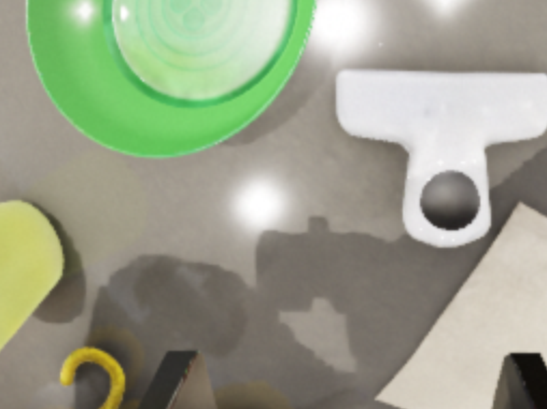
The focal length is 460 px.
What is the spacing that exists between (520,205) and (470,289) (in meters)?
0.047

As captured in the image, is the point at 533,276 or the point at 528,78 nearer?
the point at 528,78

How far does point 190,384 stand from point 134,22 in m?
0.170

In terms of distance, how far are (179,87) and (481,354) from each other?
198 mm

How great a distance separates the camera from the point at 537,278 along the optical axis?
0.647ft

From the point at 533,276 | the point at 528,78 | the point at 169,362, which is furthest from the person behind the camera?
the point at 533,276

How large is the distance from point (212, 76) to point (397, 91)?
0.081 m

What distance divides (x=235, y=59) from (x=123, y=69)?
2.14 inches

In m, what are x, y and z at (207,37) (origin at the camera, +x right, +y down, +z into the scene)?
(-0.030, -0.071, 0.191)

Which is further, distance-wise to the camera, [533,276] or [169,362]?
[533,276]

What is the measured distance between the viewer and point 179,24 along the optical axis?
0.630 ft

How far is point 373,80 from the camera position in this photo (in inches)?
6.77

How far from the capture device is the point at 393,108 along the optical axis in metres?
0.168

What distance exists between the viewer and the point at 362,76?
0.173 metres

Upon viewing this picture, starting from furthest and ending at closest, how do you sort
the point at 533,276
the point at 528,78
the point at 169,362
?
the point at 533,276
the point at 528,78
the point at 169,362

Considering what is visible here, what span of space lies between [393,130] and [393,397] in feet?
0.497

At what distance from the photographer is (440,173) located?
0.156m

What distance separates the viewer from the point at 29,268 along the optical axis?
0.212m

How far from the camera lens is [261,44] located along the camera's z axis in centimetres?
18.8

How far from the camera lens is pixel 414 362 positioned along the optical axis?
0.224 m

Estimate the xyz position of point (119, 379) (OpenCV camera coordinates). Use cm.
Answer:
(-9.2, 10.3, 25.1)

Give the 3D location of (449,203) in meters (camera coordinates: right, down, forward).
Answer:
(0.062, 0.000, 0.156)
